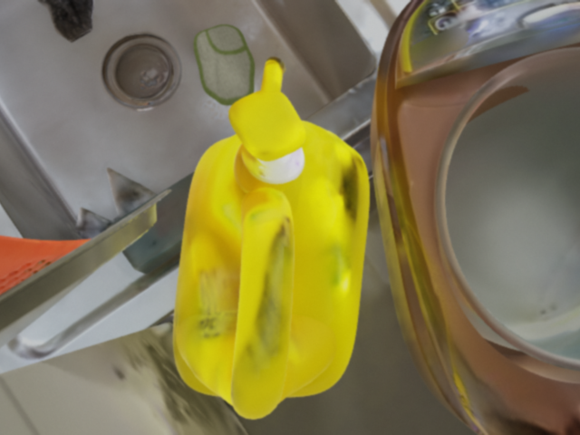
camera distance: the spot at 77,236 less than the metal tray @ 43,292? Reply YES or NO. NO.
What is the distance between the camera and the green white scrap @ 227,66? 87.6cm.
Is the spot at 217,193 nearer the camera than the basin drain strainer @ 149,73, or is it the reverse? The spot at 217,193.
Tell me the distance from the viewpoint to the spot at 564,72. 47.2cm.
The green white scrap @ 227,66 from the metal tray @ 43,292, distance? 66.2cm.
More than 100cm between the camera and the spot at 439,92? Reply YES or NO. NO.
